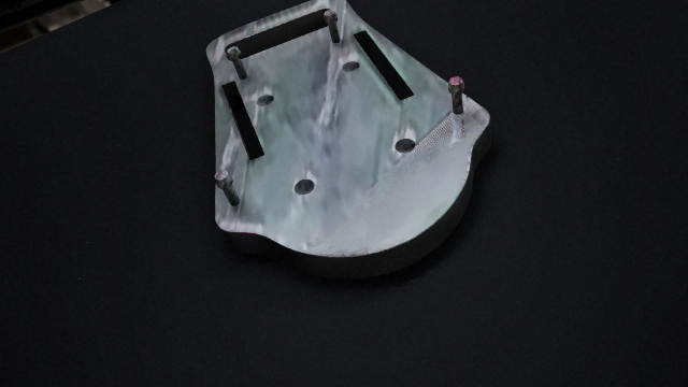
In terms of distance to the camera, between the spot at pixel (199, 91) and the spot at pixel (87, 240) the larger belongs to the spot at pixel (199, 91).
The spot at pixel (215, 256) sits 39.2 cm from the camera.
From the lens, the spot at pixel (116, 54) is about 58.3 cm away.
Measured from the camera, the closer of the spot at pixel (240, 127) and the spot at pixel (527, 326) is the spot at pixel (527, 326).
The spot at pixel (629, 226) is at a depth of 34.6 cm.
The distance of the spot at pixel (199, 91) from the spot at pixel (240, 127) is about 6.9 cm.
